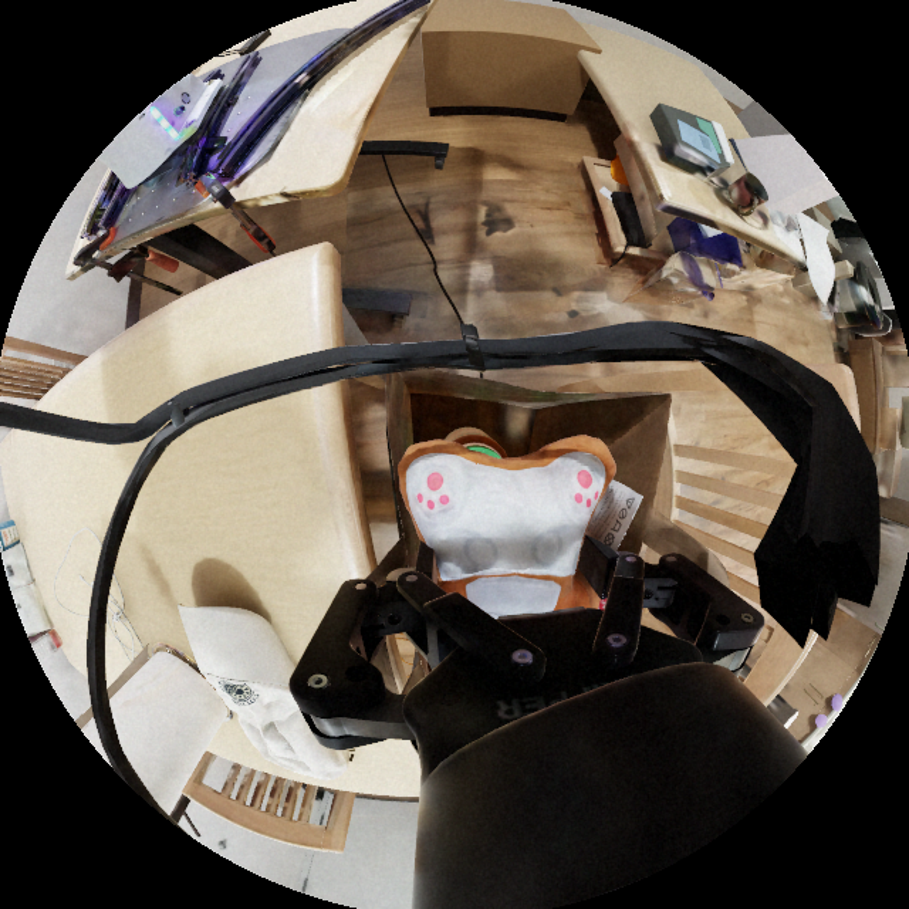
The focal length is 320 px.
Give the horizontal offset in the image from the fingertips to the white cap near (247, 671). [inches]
left: 8.6 in
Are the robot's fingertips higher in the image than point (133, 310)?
no
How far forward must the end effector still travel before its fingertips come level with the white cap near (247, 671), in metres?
0.016 m
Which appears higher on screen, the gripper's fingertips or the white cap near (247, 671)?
the gripper's fingertips
